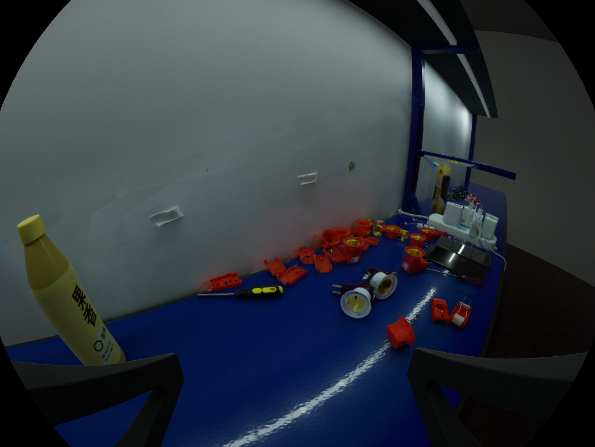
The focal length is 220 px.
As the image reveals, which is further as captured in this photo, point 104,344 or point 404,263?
point 404,263

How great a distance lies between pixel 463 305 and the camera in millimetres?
280

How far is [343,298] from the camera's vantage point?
30.3 centimetres

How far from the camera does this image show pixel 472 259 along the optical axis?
1.328 ft

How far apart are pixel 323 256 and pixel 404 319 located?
23.0cm

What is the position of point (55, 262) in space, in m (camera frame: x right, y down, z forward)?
(-0.225, 0.036, 0.111)

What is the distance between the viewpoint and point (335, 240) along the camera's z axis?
487 mm

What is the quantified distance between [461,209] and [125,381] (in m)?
0.726

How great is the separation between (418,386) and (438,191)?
0.832m

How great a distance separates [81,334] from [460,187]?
1.602 m

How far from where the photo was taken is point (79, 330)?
4.88 inches

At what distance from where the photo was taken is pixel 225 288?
1.140 feet

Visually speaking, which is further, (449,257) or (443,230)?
(443,230)

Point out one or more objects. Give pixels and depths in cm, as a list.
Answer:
- yellow drink bottle (66, 307): 11.4 cm
- white lamp socket adapter (380, 280): 31.6 cm
- red plug cover (436, 307): 28.8 cm
- yellow black container (444, 187): 68.1 cm

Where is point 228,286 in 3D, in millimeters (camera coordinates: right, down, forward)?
(-116, 106, 348)

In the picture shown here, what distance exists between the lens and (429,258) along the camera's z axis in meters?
0.429

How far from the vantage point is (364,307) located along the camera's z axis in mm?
291

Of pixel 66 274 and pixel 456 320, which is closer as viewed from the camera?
pixel 66 274
